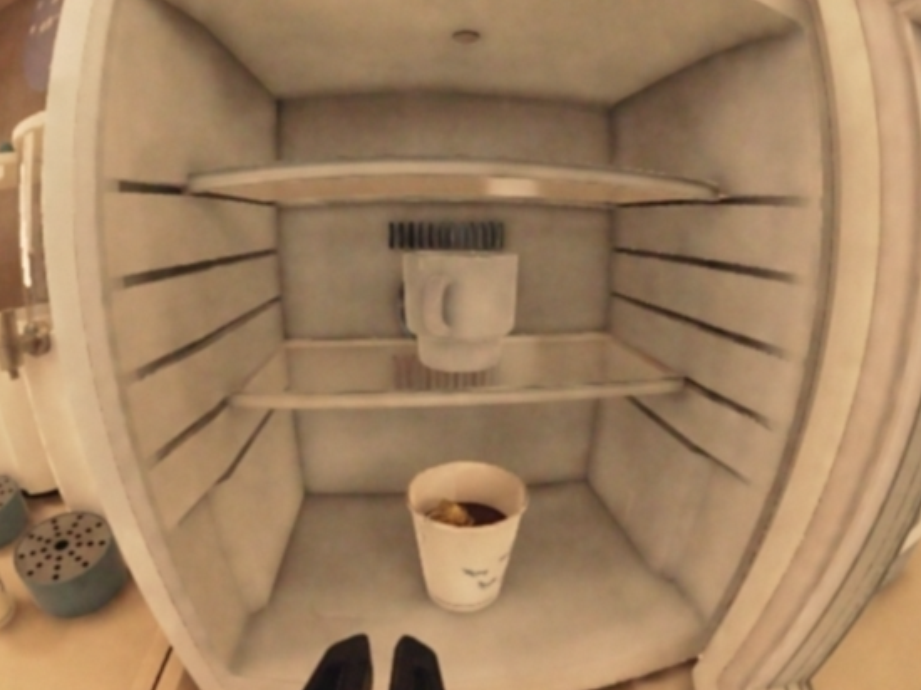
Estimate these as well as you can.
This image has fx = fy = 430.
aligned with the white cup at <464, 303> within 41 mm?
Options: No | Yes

No

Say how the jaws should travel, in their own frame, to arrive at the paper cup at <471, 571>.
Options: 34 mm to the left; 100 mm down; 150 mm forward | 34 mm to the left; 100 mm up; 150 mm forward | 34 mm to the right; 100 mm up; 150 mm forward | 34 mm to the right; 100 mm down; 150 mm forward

34 mm to the right; 100 mm down; 150 mm forward

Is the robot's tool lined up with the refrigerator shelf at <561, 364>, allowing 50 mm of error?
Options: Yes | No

No

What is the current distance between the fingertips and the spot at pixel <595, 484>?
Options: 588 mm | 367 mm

367 mm

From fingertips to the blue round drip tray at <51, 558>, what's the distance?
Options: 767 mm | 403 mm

403 mm

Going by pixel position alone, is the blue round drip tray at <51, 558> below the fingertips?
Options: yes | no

no

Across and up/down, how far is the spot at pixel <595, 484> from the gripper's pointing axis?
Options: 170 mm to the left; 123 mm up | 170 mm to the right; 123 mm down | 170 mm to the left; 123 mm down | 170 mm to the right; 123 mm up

170 mm to the right; 123 mm down

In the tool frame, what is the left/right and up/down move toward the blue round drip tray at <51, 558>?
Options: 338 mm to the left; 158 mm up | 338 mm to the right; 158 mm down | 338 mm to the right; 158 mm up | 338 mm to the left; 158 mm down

338 mm to the left; 158 mm down

